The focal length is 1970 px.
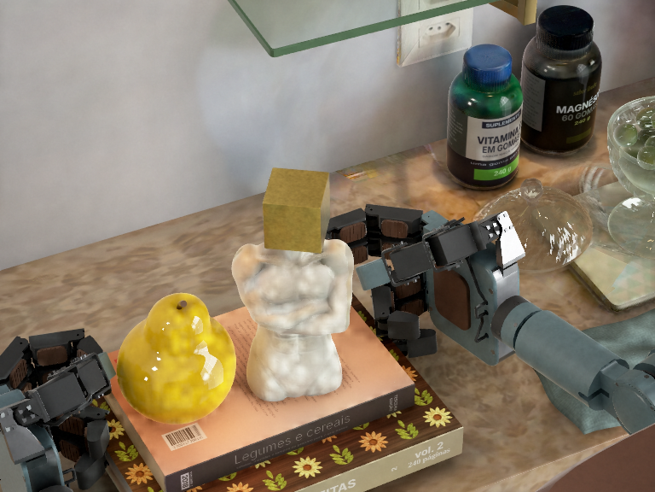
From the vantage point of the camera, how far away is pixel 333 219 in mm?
1734

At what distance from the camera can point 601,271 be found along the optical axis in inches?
72.46

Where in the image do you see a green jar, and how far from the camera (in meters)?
(494,119), 1.889 meters

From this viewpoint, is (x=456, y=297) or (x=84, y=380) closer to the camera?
(x=84, y=380)

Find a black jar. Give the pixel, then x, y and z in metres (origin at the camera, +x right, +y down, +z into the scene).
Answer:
(566,130), at (0.238, -0.115, 1.962)

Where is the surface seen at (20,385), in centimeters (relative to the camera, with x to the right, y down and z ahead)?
(-25.0, 11.4, 160.9)

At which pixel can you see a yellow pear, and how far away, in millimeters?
(181, 344), 1558 millimeters

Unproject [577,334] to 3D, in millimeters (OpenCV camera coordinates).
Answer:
(207, 73, 1628)

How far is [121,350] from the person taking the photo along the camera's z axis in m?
1.593

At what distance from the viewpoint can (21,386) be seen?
1.609 metres

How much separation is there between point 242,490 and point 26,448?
0.622 feet

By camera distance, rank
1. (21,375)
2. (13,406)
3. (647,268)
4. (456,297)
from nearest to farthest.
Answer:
(13,406) < (21,375) < (456,297) < (647,268)

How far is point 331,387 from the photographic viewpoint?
1.631 metres

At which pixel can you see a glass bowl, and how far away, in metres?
(638,219), 1.872 metres

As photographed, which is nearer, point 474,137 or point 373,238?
point 373,238

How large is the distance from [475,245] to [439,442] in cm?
16.6

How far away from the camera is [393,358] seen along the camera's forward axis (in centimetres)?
166.8

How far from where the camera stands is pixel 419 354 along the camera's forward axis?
5.652 feet

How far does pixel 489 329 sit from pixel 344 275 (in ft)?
0.608

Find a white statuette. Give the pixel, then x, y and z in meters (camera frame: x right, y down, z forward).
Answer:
(295, 273), at (-0.025, 0.022, 1.555)

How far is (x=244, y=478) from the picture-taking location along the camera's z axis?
1.595m

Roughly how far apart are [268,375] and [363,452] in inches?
3.97
